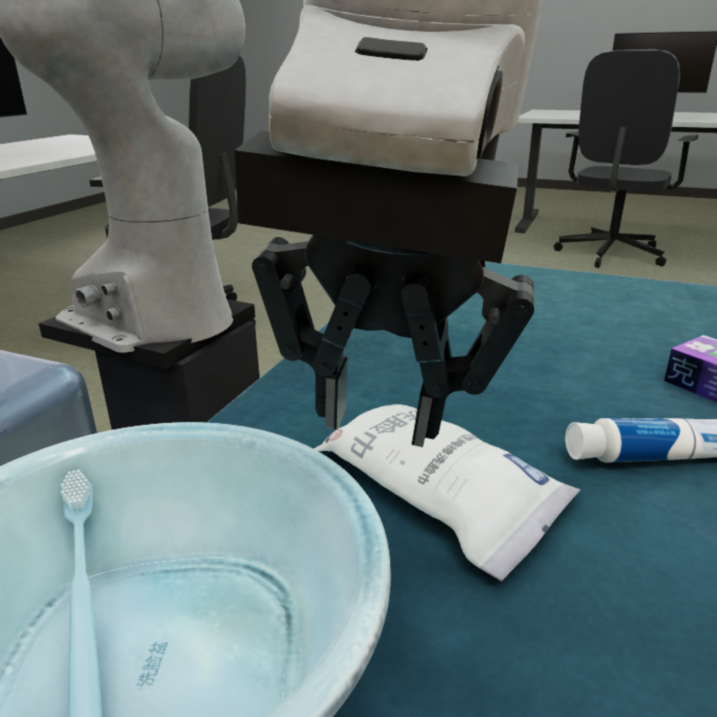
Query: Which is further into the scene, the white pack at <497, 536> or the point at <243, 679>? Tell me briefly.
Result: It's the white pack at <497, 536>.
Query: Which is further into the scene, the light blue toothbrush at <80, 678> or the point at <185, 330>? Tell me briefly.
Result: It's the point at <185, 330>.
Query: Which is further into the scene, the point at <660, 485> or the point at <287, 344>? Tell me briefly.
Result: It's the point at <660, 485>.
Query: Which is further into the scene, the point at <448, 355> or the toothpaste at <663, 442>? Tell me briefly.
Result: It's the toothpaste at <663, 442>.
Query: Which is further into the scene, the point at <117, 222> or the point at <607, 548>? Tell me briefly.
Result: It's the point at <117, 222>.
Query: How far off is the toothpaste at <663, 442> from the point at <117, 222>? Answer in centimeters. Tell me briefly.
Result: The distance is about 58.3 cm.
